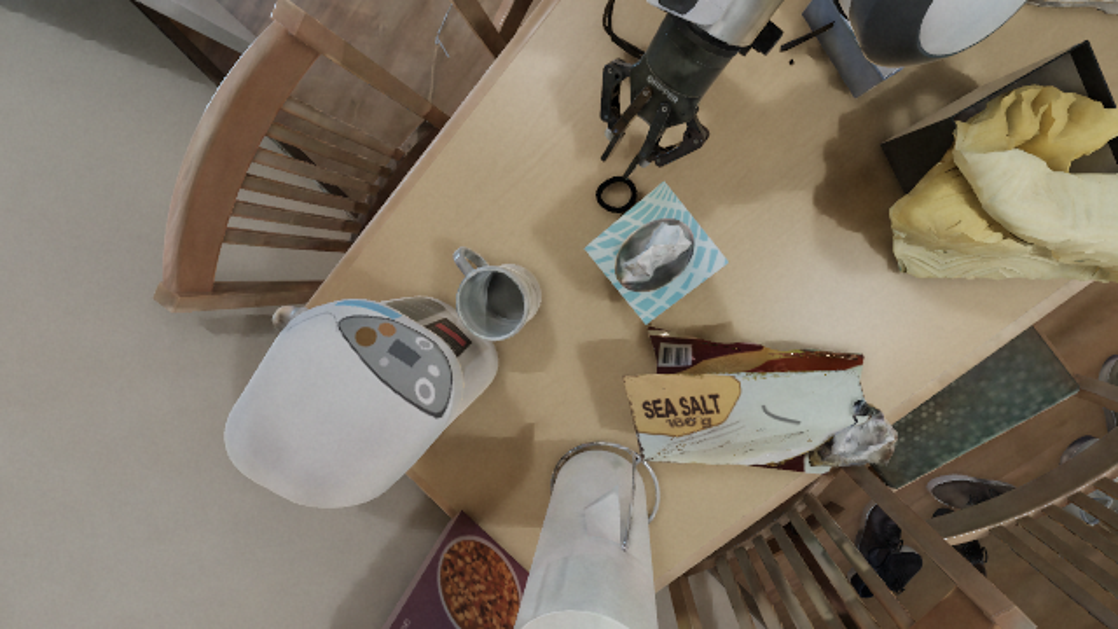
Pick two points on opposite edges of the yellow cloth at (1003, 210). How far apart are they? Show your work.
Physical span ≈ 20.8 cm
Edge pixels: (1002, 279), (1007, 92)
Span in pixels = √((1007 − 1002)² + (279 − 92)²) = 187 px
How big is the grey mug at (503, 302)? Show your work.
Physical span ≈ 10.8 cm
Edge pixels: (459, 287), (534, 314)
Span in pixels = √((534 − 459)² + (314 − 287)²) = 80 px
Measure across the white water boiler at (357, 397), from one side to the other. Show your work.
Physical span ≈ 21.9 cm
Edge pixels: (272, 317), (420, 457)
Span in pixels = √((420 − 272)² + (457 − 317)²) = 204 px
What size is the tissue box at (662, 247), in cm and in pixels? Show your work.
Physical span ≈ 11.1 cm
Edge pixels: (615, 286), (696, 221)
Span in pixels = √((696 − 615)² + (286 − 221)²) = 104 px
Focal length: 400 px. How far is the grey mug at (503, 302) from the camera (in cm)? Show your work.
Depth = focal length × physical span / span in pixels = 400 × 10.8 / 80 = 54.0 cm
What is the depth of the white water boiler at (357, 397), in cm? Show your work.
Depth = focal length × physical span / span in pixels = 400 × 21.9 / 204 = 42.9 cm
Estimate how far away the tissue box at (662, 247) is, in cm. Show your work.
Depth = focal length × physical span / span in pixels = 400 × 11.1 / 104 = 42.7 cm
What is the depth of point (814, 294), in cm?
53.7
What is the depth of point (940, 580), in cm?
134.4
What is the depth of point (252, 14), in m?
1.374
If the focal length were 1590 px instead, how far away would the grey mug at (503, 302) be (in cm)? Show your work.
Depth = focal length × physical span / span in pixels = 1590 × 10.8 / 80 = 214.7 cm
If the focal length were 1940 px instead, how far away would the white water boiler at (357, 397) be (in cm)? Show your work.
Depth = focal length × physical span / span in pixels = 1940 × 21.9 / 204 = 208.3 cm
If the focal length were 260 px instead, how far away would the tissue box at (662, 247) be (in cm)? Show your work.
Depth = focal length × physical span / span in pixels = 260 × 11.1 / 104 = 27.8 cm
